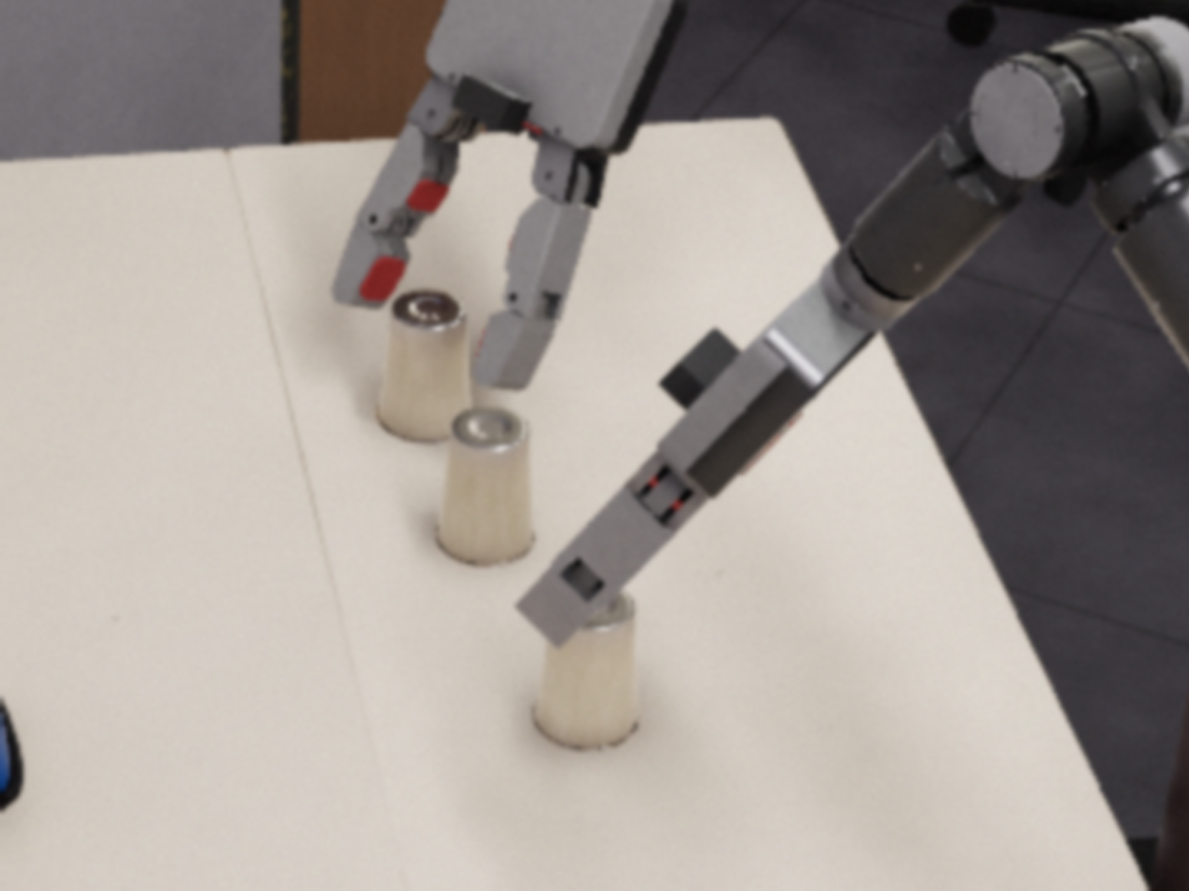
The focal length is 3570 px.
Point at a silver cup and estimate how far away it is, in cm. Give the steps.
Pixel: (480, 443)
Edge pixels: (485, 406), (485, 566)
Size in the image = 566 - 406 = 160 px
Real size ≈ 9.7 cm
Depth = focal length × real size / size in the image = 3570 × 9.7 / 160 = 216.4 cm
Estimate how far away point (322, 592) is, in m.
2.108
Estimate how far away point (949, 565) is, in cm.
218.7
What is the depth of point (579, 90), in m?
2.161
